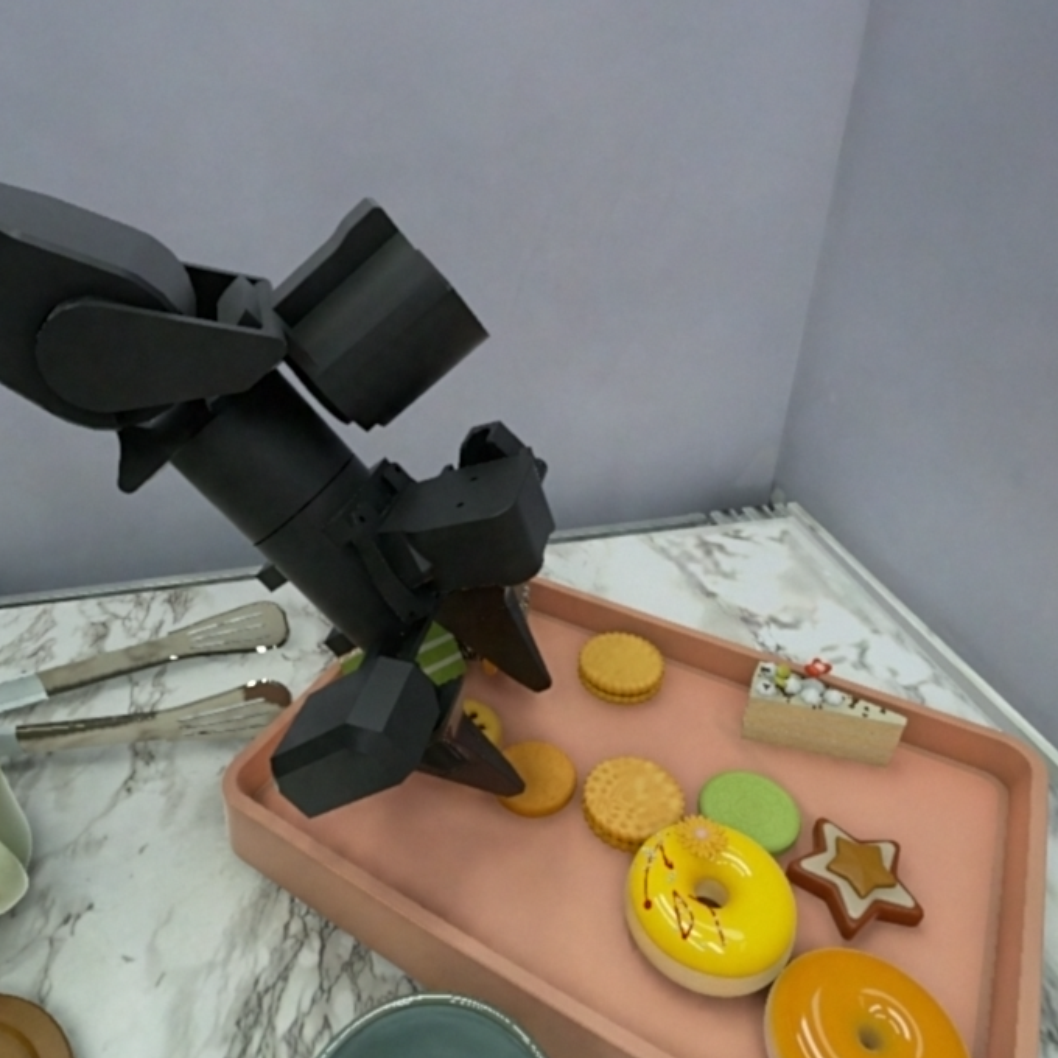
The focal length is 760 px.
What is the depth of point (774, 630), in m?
0.500
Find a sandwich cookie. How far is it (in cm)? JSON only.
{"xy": [602, 666], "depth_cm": 43.1}
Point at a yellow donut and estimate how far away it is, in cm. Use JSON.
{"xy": [696, 949], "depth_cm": 28.5}
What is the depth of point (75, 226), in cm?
25.2
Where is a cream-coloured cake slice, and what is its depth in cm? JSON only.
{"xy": [802, 711], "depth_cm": 38.1}
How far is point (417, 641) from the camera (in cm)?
30.6
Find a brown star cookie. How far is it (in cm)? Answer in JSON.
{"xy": [845, 892], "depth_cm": 31.9}
